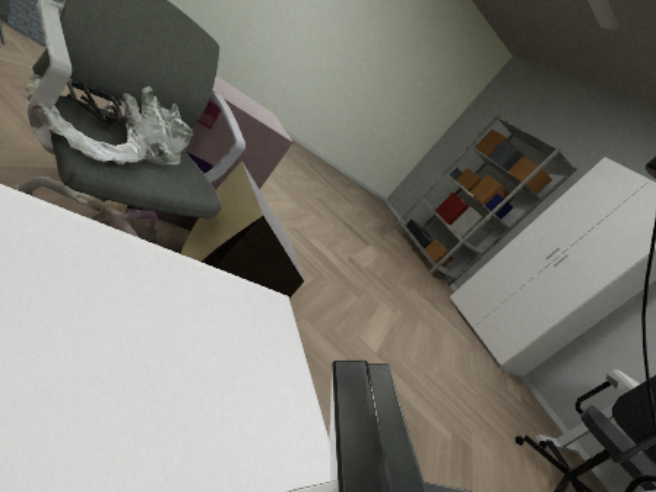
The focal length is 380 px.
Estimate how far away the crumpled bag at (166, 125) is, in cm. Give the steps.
Physical span ≈ 13.5 cm
Edges: (141, 125), (187, 125)
Span in the image = 187 − 141 = 46 px
Distance = focal length × physical span ÷ span in the image = 380 × 13.5 ÷ 46 = 111.5 cm
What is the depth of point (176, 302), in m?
0.368
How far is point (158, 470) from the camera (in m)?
0.244
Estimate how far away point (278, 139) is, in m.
1.717
